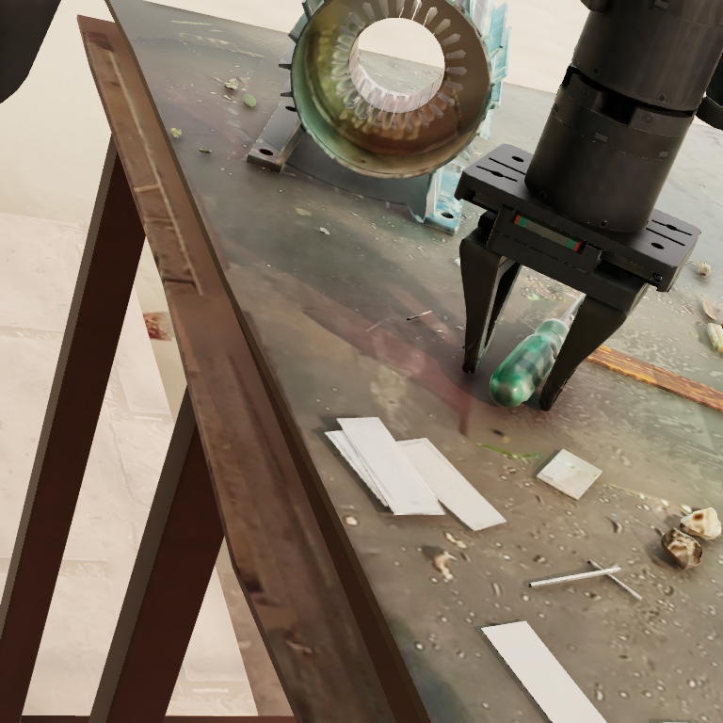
How far back from the lens is the off-white square tile at (580, 473) (cm)? Roughly is fine. Answer in a sentence.
The camera is 59 centimetres from the off-white square tile at (580, 473).

Quick one: depth of the finned motor housing at (467, 72) (cm)? Roughly is fine. Tell me briefly.
77 centimetres, roughly.

Distance between the finned motor housing at (467, 72) and the spot at pixel (586, 663) please
I need it in cm. Roughly is fine. Tell me briefly.
About 40 centimetres.

Tell me the depth offset from the white paper strip at (551, 699) to the loose paper strip at (388, 480). I need it in cm. Roughly is fine. Tell me briefly.
About 8 centimetres further away.

Is the spot at pixel (278, 367) farther from the camera than the spot at pixel (586, 663)?
yes

